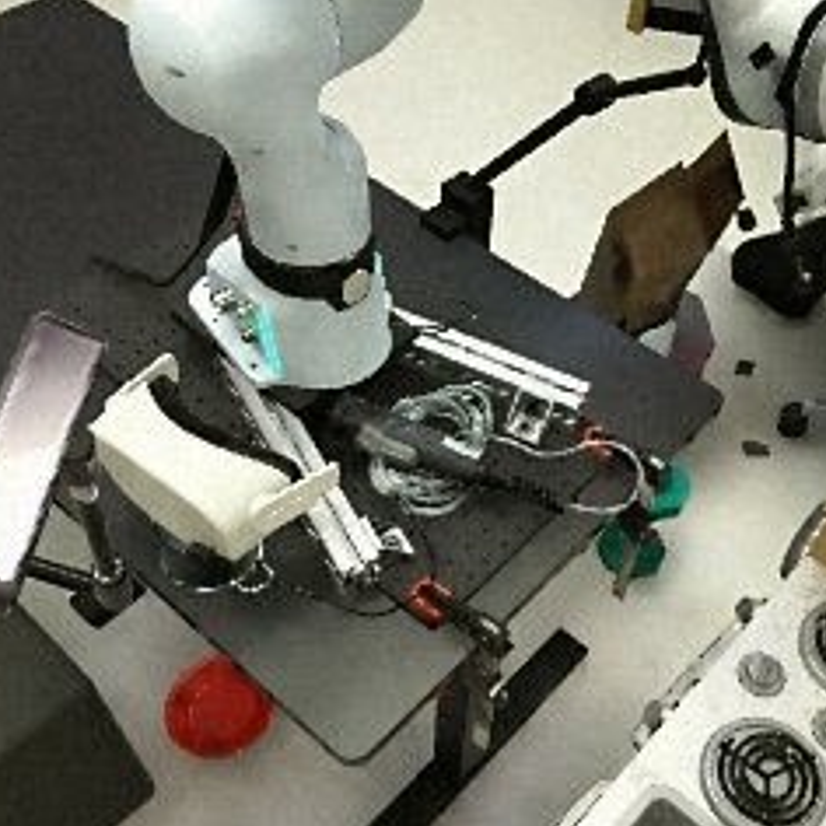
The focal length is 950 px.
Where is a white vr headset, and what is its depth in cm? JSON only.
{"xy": [218, 488], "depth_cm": 76.1}
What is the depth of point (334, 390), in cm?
95.8
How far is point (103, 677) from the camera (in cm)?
158.0
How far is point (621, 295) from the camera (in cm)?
142.2
